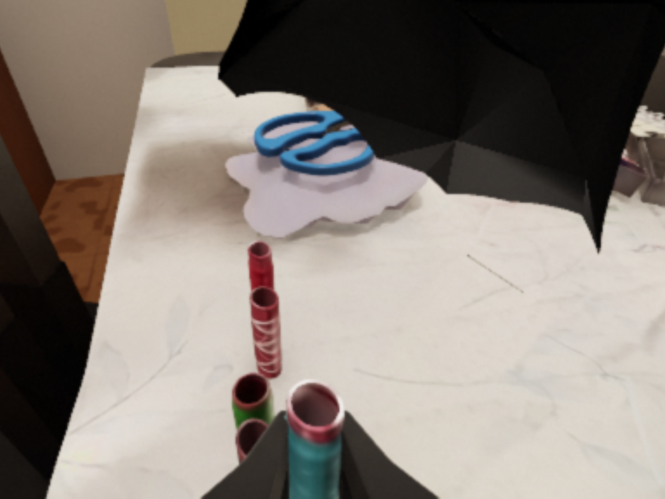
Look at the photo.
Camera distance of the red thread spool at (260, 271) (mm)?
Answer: About 222 mm
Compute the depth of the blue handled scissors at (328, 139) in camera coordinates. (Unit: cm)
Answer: About 34.1 cm
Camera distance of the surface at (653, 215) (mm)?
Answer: About 371 mm
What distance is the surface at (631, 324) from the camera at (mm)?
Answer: About 275 mm
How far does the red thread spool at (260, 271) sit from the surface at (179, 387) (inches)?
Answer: About 3.0 in
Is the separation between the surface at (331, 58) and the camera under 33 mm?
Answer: Yes
